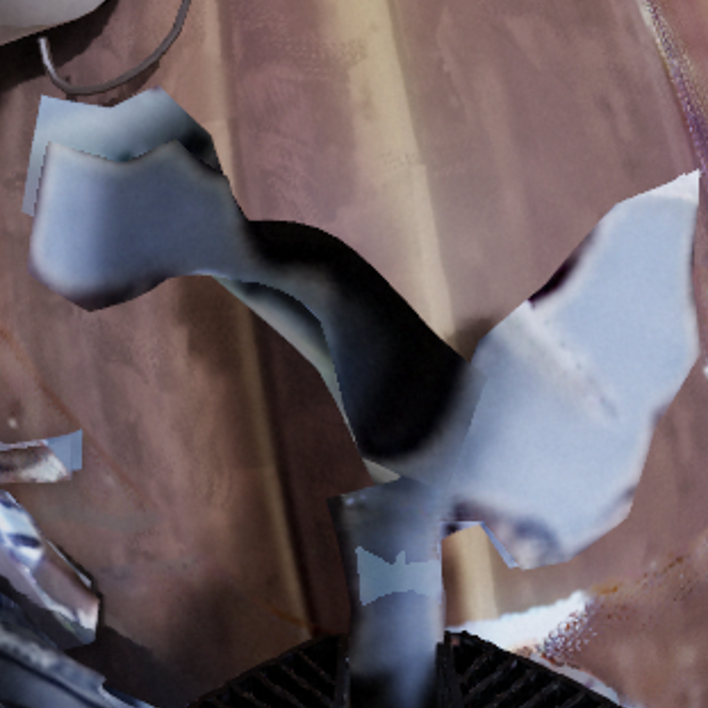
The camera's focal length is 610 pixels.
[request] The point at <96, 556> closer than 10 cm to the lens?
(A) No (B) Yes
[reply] A
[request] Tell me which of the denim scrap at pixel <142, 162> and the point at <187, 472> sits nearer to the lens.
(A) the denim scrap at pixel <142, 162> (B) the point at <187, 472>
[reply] A
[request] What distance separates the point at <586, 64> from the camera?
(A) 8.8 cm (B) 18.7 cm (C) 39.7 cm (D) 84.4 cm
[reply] B
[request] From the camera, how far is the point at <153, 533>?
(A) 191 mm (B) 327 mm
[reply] A
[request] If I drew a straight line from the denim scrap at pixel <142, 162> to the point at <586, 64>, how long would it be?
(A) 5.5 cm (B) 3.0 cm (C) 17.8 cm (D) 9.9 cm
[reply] C
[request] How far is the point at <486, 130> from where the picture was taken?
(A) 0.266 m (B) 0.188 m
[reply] B
